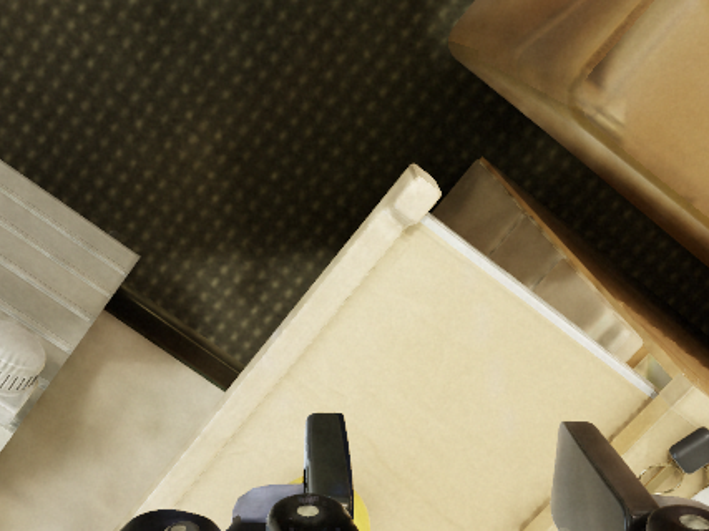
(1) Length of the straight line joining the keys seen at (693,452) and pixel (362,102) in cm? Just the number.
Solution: 78.2
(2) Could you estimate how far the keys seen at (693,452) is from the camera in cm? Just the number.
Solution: 50.3
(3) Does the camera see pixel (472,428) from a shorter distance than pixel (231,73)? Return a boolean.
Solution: true
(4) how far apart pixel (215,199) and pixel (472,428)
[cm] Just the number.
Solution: 75.2
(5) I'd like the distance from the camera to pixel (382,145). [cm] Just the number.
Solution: 119.5
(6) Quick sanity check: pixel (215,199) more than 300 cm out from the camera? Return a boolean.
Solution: false
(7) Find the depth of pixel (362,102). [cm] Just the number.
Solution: 117.5
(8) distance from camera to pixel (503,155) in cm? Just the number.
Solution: 120.5
